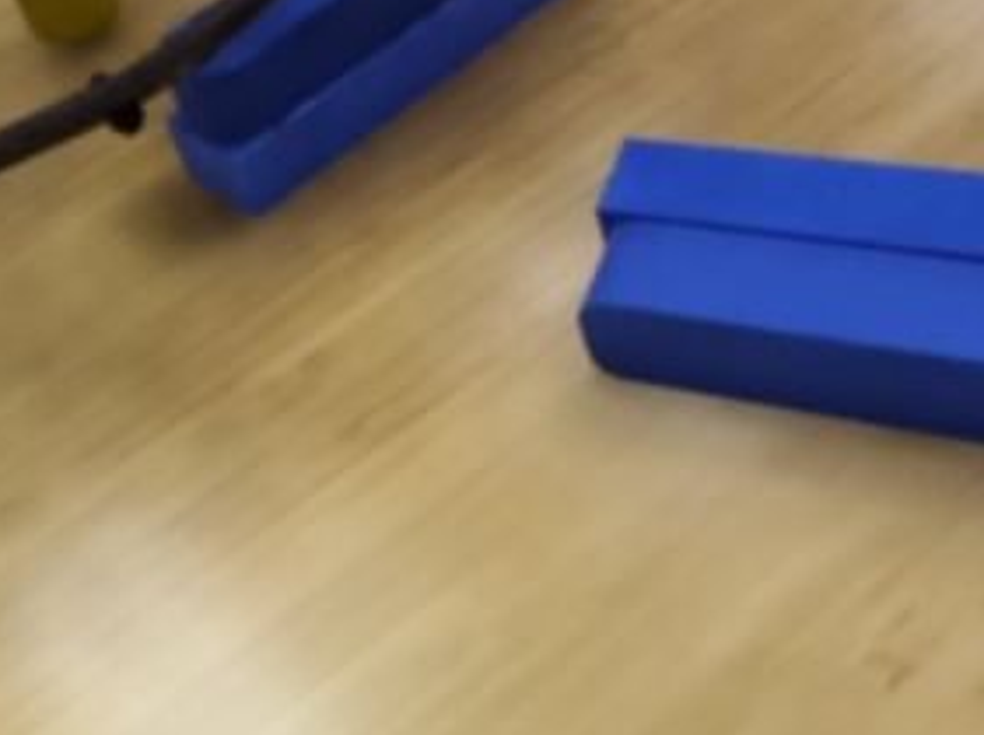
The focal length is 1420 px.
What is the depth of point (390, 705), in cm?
25.4
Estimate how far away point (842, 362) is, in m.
0.26
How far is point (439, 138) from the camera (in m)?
0.36
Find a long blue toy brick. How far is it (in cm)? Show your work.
Position in the image: (873, 257)
Endpoints: (918, 433), (951, 168)
Apparent span = sqrt((951 - 918)**2 + (433 - 168)**2) = 267 px
True span ~ 4.9 cm
Depth = focal length * true span / apparent span = 1420 * 4.9 / 267 = 26.1 cm
